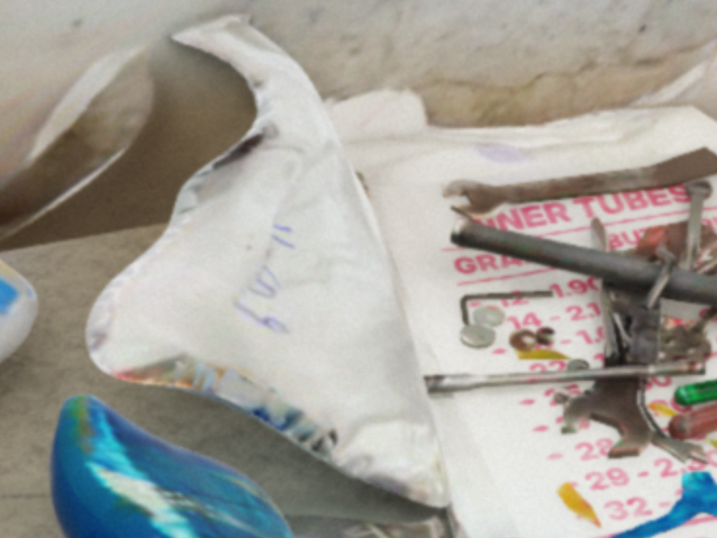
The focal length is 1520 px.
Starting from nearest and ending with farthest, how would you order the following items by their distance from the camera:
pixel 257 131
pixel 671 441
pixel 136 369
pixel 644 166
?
pixel 136 369 < pixel 671 441 < pixel 257 131 < pixel 644 166

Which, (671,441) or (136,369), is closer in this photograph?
(136,369)

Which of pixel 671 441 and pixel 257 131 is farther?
pixel 257 131

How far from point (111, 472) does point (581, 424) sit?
0.384 meters

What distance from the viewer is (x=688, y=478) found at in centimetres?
109.5

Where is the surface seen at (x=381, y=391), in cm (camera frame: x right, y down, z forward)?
(1.7, 8.8, 108.8)

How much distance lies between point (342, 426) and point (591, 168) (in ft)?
1.504

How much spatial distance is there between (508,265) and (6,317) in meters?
0.434

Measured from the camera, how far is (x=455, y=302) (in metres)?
1.276

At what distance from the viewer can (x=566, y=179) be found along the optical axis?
4.541ft

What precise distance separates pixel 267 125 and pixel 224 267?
0.536ft

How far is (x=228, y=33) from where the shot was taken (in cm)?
127.3

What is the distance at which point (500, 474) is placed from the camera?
3.628 ft

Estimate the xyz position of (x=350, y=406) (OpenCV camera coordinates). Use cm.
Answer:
(-0.5, 9.7, 106.7)

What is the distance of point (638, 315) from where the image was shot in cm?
122.7

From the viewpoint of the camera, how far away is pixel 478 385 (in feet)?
3.855

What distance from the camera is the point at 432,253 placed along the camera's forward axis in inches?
52.05
